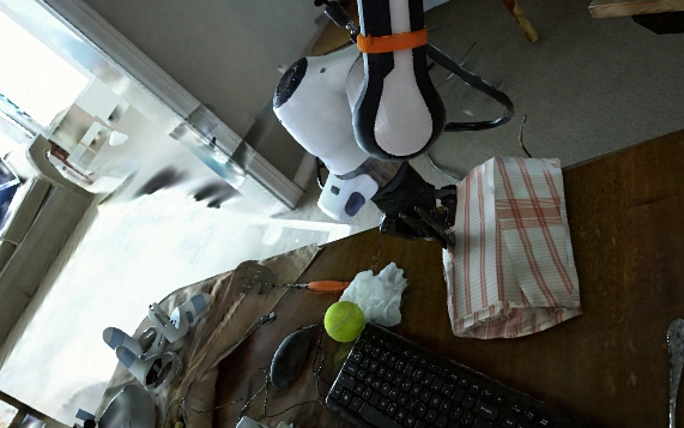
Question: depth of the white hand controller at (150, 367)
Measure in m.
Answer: ~1.29 m

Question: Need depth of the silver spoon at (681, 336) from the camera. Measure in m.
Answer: ~0.67 m

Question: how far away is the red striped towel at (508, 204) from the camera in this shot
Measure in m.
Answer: ~0.88 m

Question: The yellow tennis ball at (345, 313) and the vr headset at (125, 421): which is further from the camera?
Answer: the vr headset

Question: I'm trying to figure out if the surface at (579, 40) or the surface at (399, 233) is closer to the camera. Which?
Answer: the surface at (399, 233)

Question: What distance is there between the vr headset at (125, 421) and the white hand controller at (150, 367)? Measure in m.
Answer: ~0.12 m

